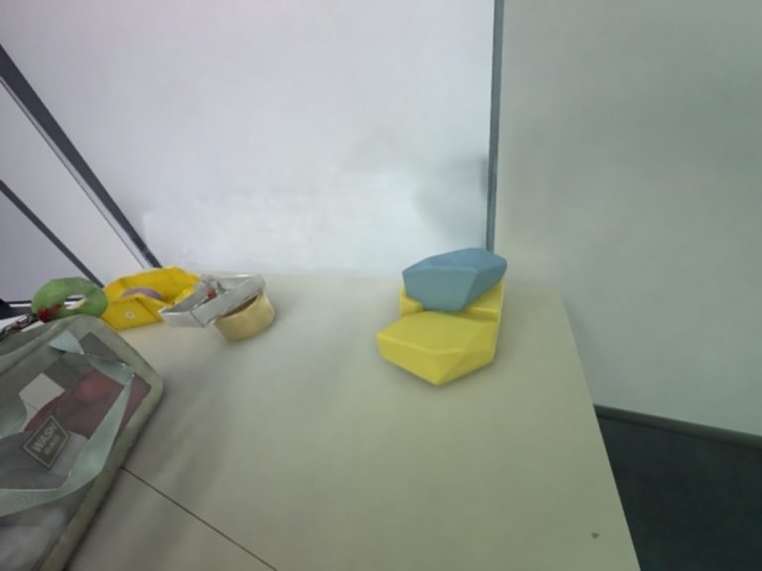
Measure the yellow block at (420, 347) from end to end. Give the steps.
True size ≈ 13.0 cm
Edge pixels: (379, 347), (495, 347)
Apparent size = 495 - 379 = 116 px
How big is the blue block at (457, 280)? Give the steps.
True size ≈ 12.5 cm
Edge pixels: (405, 292), (505, 270)
Apparent size = sqrt((505 - 405)^2 + (292 - 270)^2) = 102 px
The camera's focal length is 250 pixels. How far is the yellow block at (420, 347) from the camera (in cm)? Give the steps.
Depth = focal length * true size / apparent size = 250 * 13.0 / 116 = 28.0 cm
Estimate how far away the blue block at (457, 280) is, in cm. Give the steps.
Depth = focal length * true size / apparent size = 250 * 12.5 / 102 = 30.6 cm
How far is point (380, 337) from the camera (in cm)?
29.1
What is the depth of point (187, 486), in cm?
25.8
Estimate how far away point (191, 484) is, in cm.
25.9
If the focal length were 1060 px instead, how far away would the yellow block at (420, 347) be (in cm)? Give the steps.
Depth = focal length * true size / apparent size = 1060 * 13.0 / 116 = 118.8 cm
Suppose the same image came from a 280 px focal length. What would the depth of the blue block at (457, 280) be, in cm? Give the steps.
Depth = focal length * true size / apparent size = 280 * 12.5 / 102 = 34.3 cm
